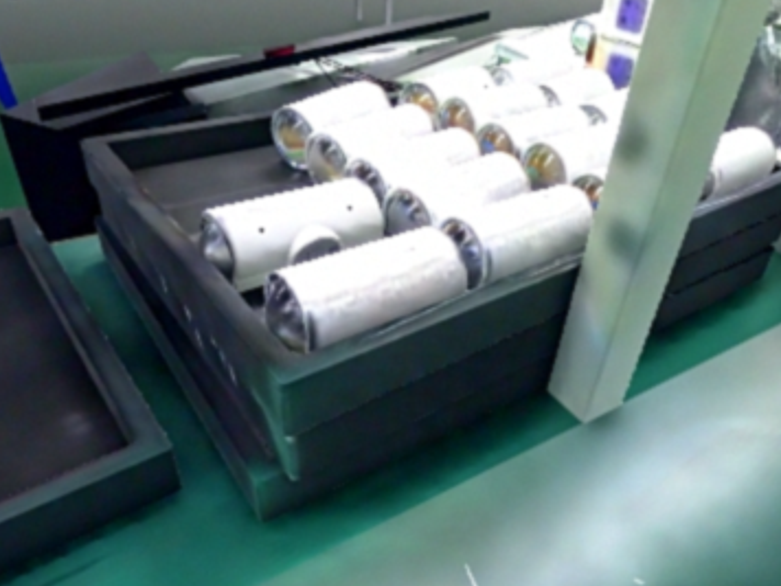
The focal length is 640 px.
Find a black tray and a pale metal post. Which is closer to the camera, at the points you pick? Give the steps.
Black tray: at (235, 152), depth ≈ 57.0 cm
Pale metal post: at (678, 134), depth ≈ 32.6 cm
Depths: 32.6 < 57.0
Closer: pale metal post
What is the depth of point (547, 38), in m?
1.128
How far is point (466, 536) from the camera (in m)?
0.373
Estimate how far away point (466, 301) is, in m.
0.372
